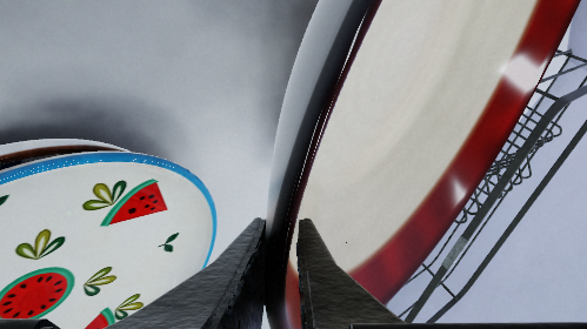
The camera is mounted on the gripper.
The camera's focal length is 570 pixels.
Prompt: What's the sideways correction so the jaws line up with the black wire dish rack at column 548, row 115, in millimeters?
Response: The horizontal offset in the image from the tool tip to the black wire dish rack at column 548, row 115 is 203 mm to the right.

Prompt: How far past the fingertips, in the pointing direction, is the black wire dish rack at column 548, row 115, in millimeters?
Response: Measured along the approach axis, the fingertips are short of the black wire dish rack at column 548, row 115 by 254 mm.

